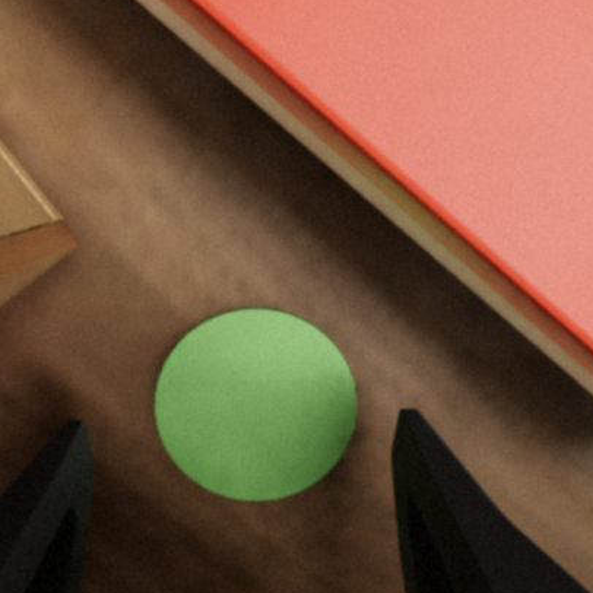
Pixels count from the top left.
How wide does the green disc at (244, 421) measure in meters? 0.043 m.
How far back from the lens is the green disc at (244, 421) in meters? 0.152 m.
